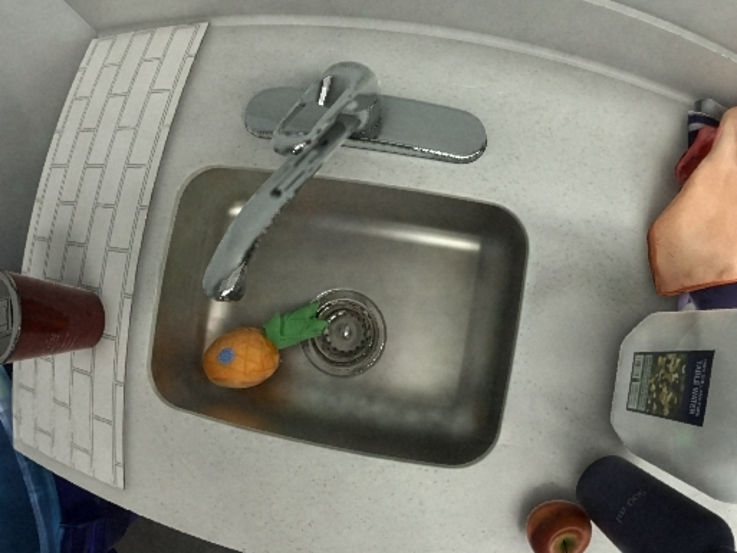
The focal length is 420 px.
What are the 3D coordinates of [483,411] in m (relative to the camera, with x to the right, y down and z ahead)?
(0.143, 0.171, 0.498)

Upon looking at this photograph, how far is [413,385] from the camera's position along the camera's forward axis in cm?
53.5

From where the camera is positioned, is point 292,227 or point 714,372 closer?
point 714,372

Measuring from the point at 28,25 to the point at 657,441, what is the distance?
879 millimetres

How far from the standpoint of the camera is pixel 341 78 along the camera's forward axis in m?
0.315

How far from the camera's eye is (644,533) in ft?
0.729

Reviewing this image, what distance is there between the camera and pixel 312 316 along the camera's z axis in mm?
540

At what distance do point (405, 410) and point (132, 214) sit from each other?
41.4cm

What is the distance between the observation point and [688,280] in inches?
13.82

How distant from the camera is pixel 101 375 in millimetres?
416

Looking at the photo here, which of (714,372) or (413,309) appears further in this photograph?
(413,309)

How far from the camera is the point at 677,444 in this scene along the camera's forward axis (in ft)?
0.771

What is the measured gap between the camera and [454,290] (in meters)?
0.544

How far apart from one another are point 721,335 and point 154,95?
0.622 m

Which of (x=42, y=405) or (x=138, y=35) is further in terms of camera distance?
(x=138, y=35)

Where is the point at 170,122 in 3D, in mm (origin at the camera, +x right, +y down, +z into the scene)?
(-236, -180, 439)

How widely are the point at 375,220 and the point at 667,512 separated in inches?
18.31
